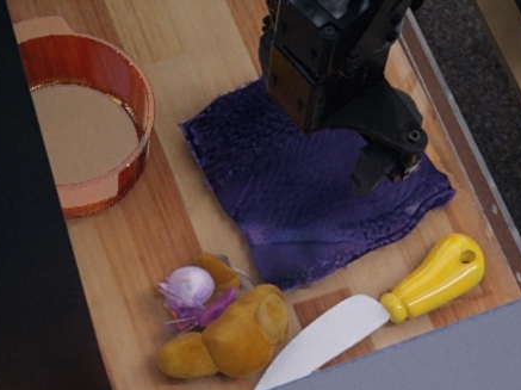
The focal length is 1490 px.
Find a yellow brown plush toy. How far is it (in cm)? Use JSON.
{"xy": [239, 342], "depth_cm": 66.0}
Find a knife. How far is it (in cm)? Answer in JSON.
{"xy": [329, 330], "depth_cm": 69.0}
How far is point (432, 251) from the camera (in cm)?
70.8
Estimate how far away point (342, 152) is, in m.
0.73
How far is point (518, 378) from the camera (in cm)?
42.9
